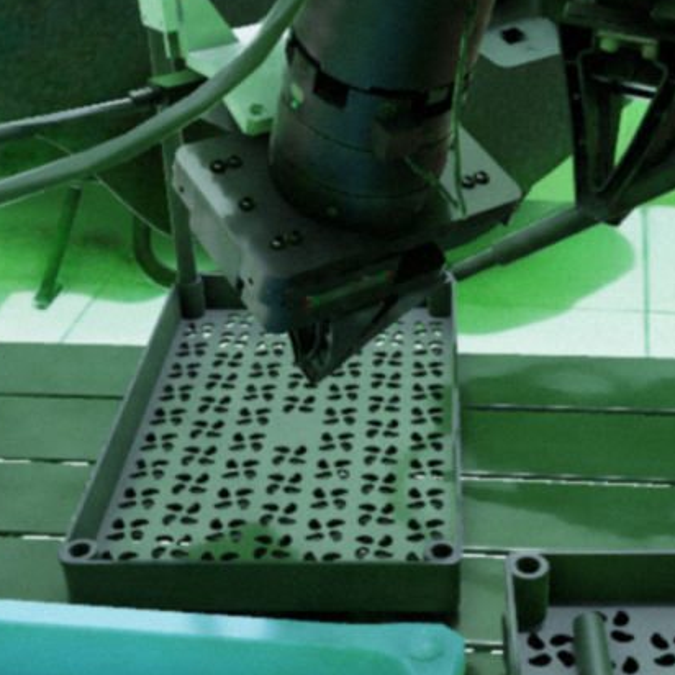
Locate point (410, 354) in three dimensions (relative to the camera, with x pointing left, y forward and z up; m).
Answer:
(-0.042, 0.711, -0.010)

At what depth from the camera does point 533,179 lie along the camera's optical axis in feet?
5.367

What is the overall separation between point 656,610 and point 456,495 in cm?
10.8

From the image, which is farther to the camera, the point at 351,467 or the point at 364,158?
the point at 351,467

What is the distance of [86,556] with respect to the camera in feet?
1.719

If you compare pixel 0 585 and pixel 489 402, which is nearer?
pixel 0 585

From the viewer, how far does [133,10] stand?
5.084 ft

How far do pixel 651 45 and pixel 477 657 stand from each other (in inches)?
10.16

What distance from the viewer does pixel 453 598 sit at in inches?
20.39

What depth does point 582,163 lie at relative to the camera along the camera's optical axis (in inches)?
20.74

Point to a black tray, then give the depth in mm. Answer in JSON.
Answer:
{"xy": [670, 590], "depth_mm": 475}

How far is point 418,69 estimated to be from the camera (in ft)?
1.141

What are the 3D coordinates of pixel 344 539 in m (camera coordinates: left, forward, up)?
(-0.003, 0.563, -0.092)

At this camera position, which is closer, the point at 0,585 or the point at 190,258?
the point at 0,585

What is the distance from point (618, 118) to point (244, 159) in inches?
8.36

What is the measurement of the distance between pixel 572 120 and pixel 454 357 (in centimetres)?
17.2

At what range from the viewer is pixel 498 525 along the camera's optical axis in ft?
1.899

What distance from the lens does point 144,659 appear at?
16.25 inches
